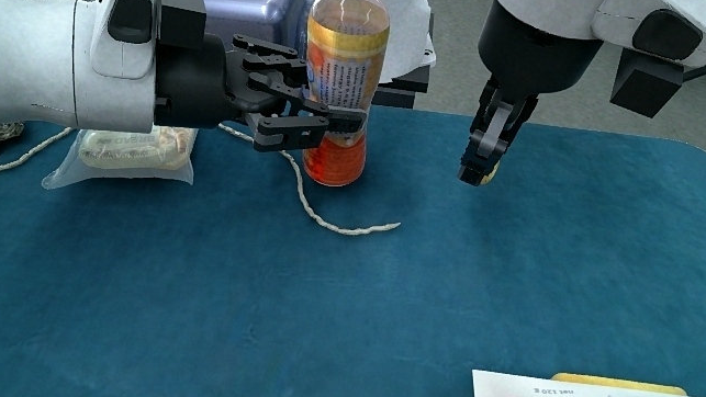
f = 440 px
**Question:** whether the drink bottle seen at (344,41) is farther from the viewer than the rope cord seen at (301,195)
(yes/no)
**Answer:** no

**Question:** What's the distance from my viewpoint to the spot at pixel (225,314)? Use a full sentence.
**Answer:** The scene depth at the spot at pixel (225,314) is 14.8 inches.

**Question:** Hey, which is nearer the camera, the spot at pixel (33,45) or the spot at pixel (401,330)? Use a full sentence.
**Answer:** Between the spot at pixel (33,45) and the spot at pixel (401,330), the one that comes first in depth is the spot at pixel (33,45).

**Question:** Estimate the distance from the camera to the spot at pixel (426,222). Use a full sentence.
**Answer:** Seen from the camera, the spot at pixel (426,222) lies at a depth of 17.7 inches.

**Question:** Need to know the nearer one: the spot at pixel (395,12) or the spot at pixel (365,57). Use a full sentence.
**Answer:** Comparing the spot at pixel (395,12) with the spot at pixel (365,57), the nearer to the camera is the spot at pixel (365,57).

